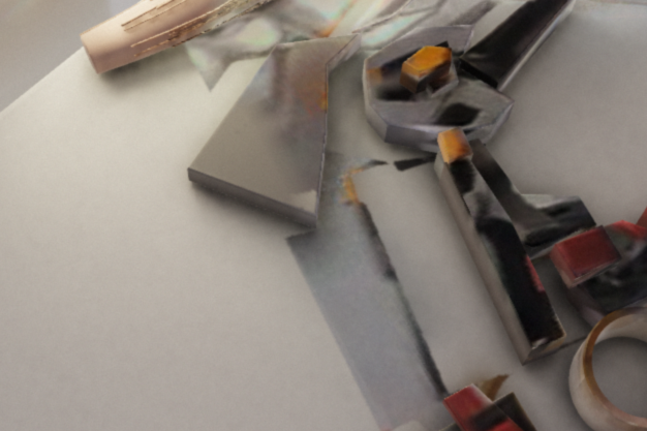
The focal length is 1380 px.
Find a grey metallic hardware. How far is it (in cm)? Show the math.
Position in the image: (400, 98)
Opposite edges: (462, 24), (499, 130)
Span in pixels = √((499 − 462)² + (130 − 24)²) = 112 px
True span ≈ 7.4 cm
Distance = focal length × true span / span in pixels = 1380 × 7.4 / 112 = 91.2 cm
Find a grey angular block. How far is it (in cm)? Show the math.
Position in the image: (289, 99)
Opposite edges: (250, 203), (289, 42)
Span in pixels = √((289 − 250)² + (203 − 42)²) = 166 px
True span ≈ 11.3 cm
Distance = focal length × true span / span in pixels = 1380 × 11.3 / 166 = 93.9 cm
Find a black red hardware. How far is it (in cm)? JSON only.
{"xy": [619, 248], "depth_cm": 84.7}
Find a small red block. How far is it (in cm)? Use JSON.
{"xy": [493, 426], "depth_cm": 79.3}
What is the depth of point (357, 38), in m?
0.922
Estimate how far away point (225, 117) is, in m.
0.888
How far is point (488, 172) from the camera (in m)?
0.873
